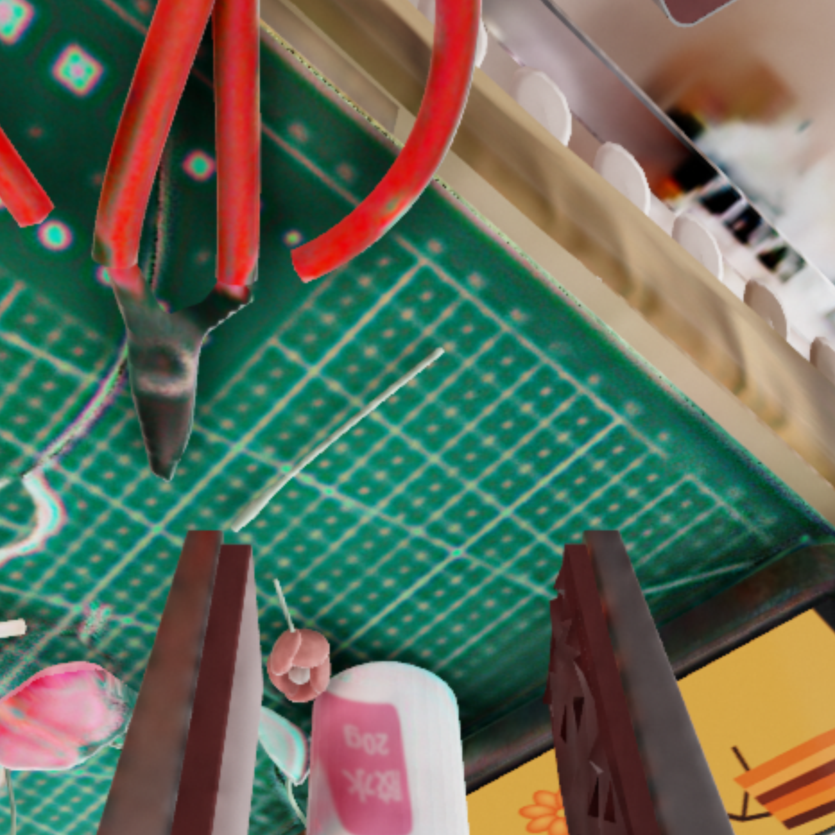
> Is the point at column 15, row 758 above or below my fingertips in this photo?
The point at column 15, row 758 appears below the fingertips in the photo.
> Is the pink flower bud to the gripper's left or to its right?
left
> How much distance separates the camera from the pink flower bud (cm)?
About 22.5 cm from the camera.
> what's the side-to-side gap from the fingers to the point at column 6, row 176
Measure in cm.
That's 5.8 cm to the left.
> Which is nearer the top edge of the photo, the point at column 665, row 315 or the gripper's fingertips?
The point at column 665, row 315 is nearer the top of the photo than the gripper's fingertips.
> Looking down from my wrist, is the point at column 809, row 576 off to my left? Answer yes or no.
No.
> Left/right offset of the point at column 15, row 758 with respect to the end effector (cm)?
Looks like 7.9 cm to the left.
